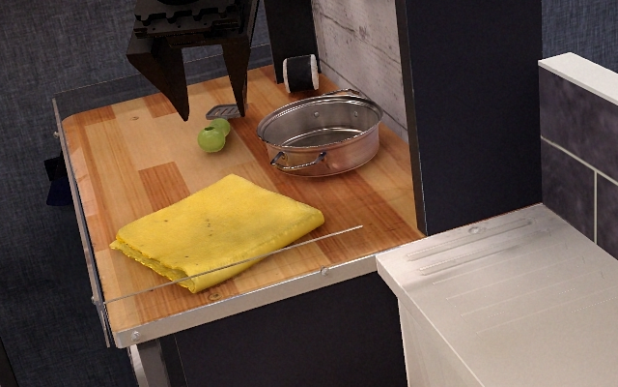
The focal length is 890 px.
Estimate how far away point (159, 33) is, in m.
0.657
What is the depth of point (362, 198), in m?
0.615
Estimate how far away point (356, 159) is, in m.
0.650
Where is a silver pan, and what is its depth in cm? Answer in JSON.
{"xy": [346, 131], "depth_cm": 71.6}
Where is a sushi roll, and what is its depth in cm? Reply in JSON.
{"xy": [301, 69], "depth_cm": 79.4}
